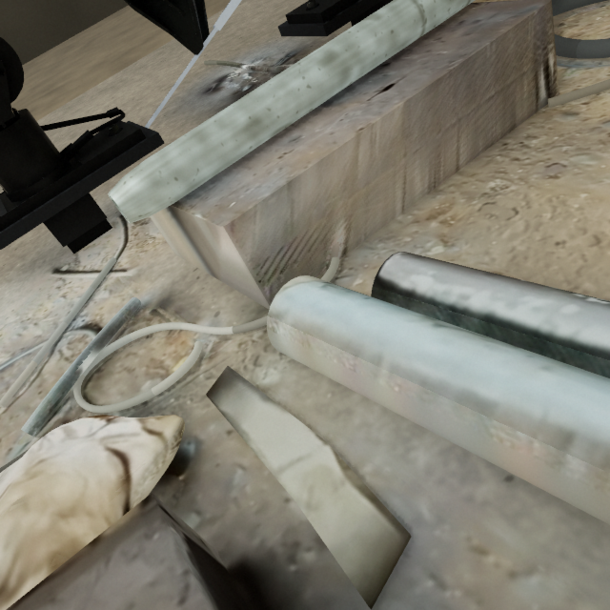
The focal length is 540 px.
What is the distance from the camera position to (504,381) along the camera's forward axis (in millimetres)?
197

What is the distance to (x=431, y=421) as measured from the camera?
0.719ft

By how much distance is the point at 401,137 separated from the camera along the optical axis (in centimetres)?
35.3

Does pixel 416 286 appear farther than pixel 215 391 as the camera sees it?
No

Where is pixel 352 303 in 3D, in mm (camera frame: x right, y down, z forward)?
(23, -1, 260)

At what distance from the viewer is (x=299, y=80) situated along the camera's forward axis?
36.8 centimetres

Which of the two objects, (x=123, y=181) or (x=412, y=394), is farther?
(x=123, y=181)

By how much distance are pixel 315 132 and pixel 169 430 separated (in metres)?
0.22

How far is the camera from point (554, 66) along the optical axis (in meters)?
0.40

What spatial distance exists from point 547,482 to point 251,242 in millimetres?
209

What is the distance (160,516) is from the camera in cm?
20.1

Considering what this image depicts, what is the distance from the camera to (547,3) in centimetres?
37.1

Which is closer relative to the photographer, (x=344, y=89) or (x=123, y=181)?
(x=123, y=181)

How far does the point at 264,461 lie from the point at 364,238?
174 millimetres

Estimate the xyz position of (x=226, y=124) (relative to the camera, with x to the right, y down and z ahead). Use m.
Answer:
(-0.052, -0.119, 0.355)

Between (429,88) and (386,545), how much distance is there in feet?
0.91

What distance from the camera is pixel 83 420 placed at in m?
0.28

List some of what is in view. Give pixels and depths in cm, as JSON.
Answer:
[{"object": "pale green-white pipe", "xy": [339, 69], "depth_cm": 37.7}, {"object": "light grey cable", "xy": [34, 362], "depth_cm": 41.5}, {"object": "beige-grey strip", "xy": [361, 547], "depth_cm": 21.7}]
